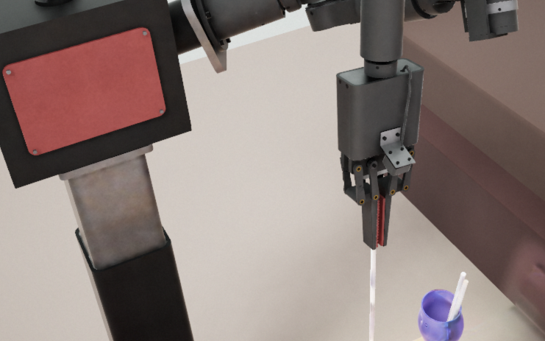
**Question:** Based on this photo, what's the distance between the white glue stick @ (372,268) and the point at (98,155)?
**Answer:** 0.56 meters

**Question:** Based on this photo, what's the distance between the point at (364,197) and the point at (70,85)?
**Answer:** 0.56 meters

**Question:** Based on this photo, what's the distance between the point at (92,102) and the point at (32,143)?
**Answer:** 0.12 meters

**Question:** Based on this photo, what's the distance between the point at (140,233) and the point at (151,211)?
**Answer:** 0.05 meters

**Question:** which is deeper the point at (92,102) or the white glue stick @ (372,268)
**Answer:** the point at (92,102)

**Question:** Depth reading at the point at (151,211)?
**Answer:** 1.47 meters

